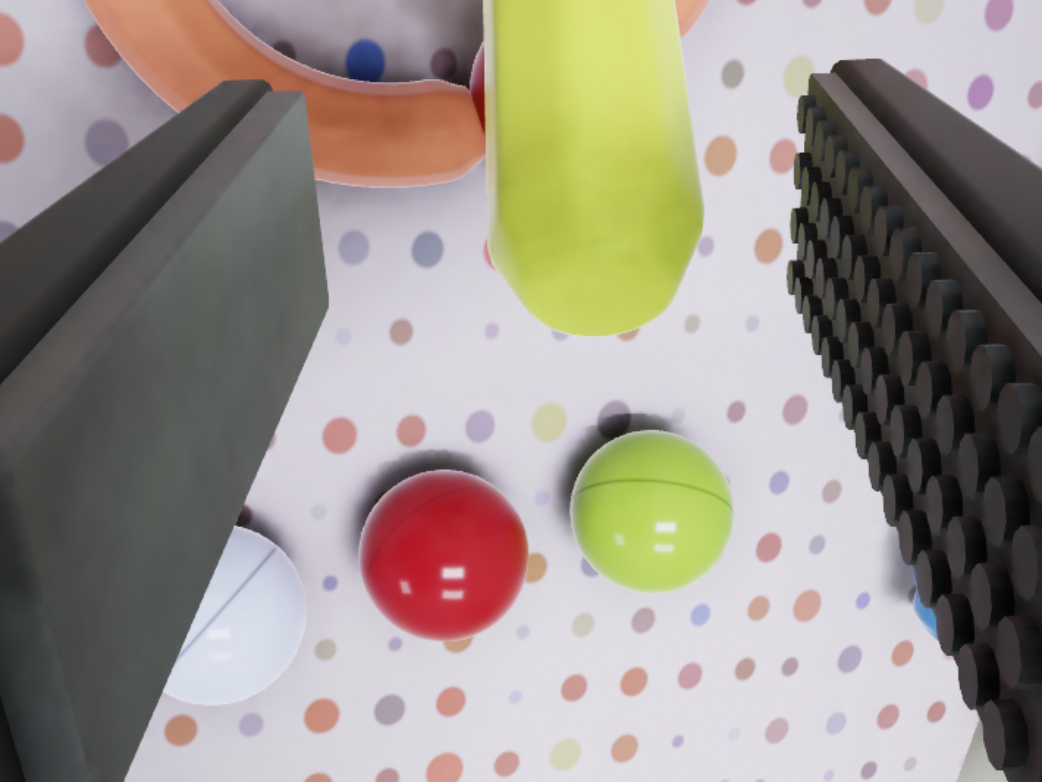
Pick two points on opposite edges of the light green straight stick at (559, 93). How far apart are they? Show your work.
Physical size ≈ 1.8 cm
Endpoints: (484, 96), (688, 90)
Apparent size = sqrt((688 - 484)^2 + (96 - 90)^2) = 204 px
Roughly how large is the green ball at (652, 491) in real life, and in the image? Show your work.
Physical size ≈ 3.4 cm
Endpoints: (652, 429), (652, 593)
Apparent size = 593 - 429 = 164 px
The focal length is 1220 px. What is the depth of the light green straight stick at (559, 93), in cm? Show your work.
Distance from the camera = focal length * physical size / apparent size = 1220 * 1.8 / 204 = 10.8 cm
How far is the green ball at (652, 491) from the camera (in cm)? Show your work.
Distance from the camera = focal length * physical size / apparent size = 1220 * 3.4 / 164 = 25.3 cm
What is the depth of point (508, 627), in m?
0.283
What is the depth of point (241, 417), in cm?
8.2
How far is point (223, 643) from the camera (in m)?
0.224
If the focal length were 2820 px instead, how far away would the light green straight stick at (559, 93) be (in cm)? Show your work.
Distance from the camera = focal length * physical size / apparent size = 2820 * 1.8 / 204 = 24.9 cm
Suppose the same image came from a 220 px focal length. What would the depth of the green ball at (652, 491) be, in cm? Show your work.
Distance from the camera = focal length * physical size / apparent size = 220 * 3.4 / 164 = 4.6 cm
